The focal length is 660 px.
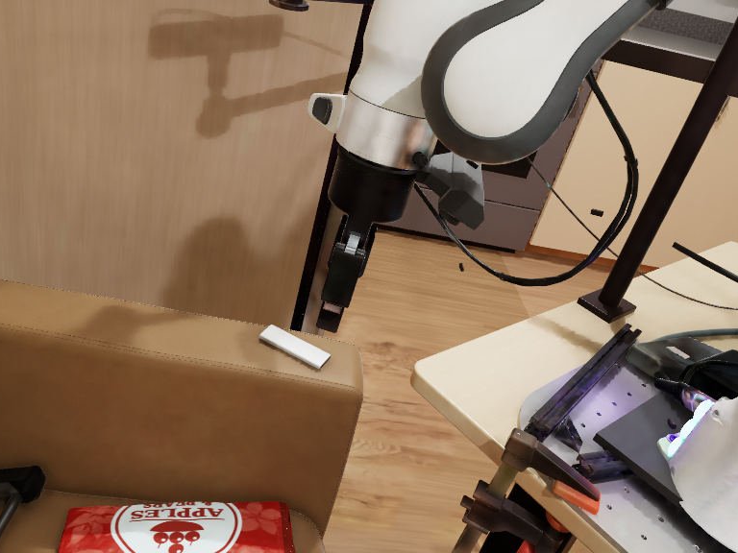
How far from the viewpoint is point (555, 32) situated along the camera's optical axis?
41.6 centimetres

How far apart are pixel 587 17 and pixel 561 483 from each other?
1.523ft

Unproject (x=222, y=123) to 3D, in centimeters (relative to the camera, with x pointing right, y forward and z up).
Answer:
(-26.3, 117.6, 27.5)

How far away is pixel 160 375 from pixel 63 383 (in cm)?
12.5

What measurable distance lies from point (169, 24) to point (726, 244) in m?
1.189

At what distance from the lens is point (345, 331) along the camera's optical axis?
211.0cm

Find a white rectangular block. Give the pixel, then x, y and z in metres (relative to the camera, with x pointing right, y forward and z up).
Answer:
(302,353), at (-0.086, 0.843, -0.099)

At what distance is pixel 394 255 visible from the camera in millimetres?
2620

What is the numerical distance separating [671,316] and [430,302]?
1312 millimetres

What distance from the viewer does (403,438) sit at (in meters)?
1.768

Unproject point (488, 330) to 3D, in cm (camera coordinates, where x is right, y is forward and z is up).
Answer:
(41.0, 232.3, -18.7)

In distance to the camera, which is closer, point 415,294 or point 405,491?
point 405,491

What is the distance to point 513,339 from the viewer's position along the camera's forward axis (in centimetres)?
93.0

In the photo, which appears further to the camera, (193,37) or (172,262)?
(172,262)

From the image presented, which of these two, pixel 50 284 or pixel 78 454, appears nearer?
pixel 78 454

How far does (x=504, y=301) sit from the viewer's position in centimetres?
251.9

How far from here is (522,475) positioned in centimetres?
72.4

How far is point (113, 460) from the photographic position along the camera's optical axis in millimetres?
878
